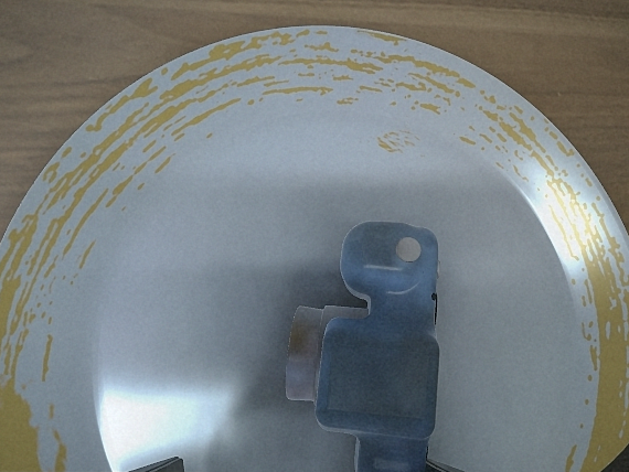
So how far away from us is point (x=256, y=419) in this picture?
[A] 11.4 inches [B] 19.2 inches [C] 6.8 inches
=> C
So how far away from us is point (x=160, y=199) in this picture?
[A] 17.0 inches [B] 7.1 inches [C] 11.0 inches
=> B
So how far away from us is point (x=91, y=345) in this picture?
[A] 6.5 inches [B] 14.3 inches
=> A
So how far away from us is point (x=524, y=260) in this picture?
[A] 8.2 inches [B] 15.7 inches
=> A
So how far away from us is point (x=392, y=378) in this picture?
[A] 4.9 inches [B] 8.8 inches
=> A
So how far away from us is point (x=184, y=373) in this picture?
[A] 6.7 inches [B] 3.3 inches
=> A
